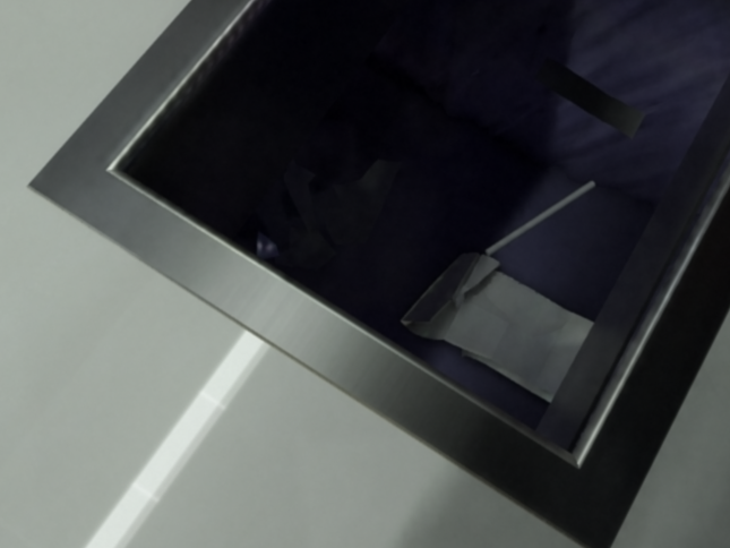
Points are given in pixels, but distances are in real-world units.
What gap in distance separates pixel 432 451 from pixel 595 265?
43.6 cm

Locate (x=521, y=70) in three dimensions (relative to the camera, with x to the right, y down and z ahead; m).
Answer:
(0.143, -0.181, 0.499)

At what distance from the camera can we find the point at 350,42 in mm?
250

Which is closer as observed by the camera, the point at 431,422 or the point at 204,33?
the point at 431,422

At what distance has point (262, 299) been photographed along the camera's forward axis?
15.4 centimetres

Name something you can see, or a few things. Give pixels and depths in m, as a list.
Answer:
- white paper (473, 306): 0.502 m

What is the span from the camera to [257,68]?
0.204m

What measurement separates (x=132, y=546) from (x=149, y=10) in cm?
15.8

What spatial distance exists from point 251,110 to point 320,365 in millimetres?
111

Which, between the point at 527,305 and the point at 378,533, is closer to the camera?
the point at 378,533

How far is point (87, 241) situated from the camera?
16.4 cm

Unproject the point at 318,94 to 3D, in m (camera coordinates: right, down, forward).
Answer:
(-0.019, -0.076, 0.248)

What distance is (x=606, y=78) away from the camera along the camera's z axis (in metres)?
0.442

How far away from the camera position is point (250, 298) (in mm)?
154

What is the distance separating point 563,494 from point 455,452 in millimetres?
30

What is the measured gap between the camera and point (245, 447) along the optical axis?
0.143 metres

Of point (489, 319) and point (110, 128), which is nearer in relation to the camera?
point (110, 128)

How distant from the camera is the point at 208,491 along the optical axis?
5.50 inches
